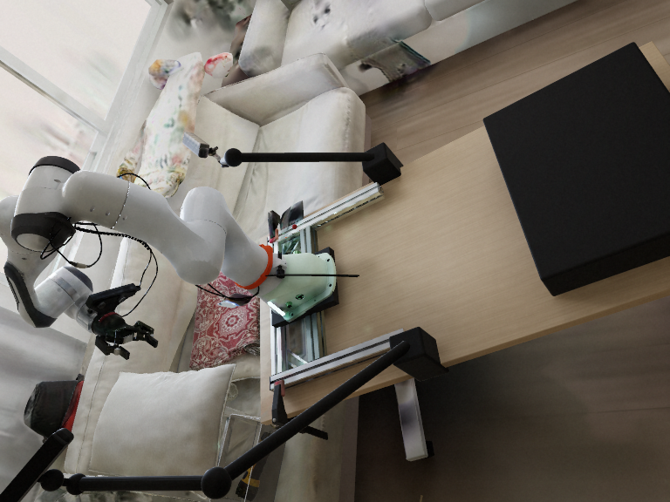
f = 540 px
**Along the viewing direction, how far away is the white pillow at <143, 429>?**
Roughly 1.62 metres

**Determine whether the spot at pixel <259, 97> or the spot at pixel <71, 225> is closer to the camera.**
The spot at pixel <71, 225>

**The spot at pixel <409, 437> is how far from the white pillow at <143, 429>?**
Roughly 0.87 metres

